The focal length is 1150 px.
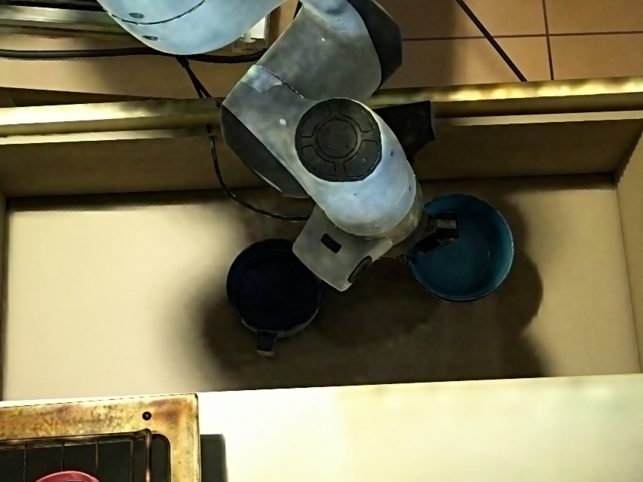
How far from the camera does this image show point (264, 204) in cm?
134.1

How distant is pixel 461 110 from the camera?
1200 mm

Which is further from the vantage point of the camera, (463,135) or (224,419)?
(463,135)

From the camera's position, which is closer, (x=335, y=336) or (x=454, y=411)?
(x=454, y=411)

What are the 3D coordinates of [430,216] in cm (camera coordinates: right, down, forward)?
(10.7, -2.4, 113.2)

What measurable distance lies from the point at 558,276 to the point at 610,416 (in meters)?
0.304

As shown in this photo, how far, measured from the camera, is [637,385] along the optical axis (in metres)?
1.044

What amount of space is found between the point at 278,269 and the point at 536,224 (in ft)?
1.002

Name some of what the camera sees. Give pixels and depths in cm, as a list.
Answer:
- dark blue container (252, 290): 130.4 cm
- wire rack (15, 441): 88.7 cm

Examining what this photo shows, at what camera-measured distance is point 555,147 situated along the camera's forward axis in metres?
1.274

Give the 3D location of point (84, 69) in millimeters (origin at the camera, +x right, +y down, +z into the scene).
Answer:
(-271, -195, 1310)

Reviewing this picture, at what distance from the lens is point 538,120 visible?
3.956 ft

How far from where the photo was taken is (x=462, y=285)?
1.248 meters

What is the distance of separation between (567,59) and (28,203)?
1.204m

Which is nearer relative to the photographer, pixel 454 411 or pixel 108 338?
pixel 454 411

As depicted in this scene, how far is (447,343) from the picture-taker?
129.0 centimetres

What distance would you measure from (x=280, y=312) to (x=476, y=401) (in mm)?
324

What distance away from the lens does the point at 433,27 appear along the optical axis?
2.196 metres
